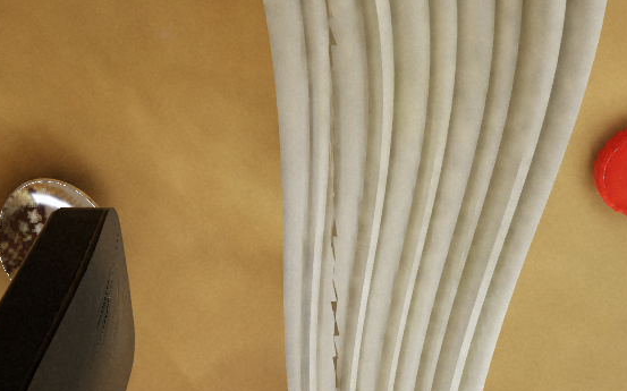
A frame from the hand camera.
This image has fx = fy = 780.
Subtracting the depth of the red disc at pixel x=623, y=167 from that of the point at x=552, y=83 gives -18 cm.
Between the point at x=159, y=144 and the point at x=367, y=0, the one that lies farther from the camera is the point at x=159, y=144.
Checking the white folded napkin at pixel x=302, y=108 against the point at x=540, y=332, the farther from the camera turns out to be the point at x=540, y=332.
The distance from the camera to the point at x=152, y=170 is 26 cm.
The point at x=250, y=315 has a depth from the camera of 29 cm.
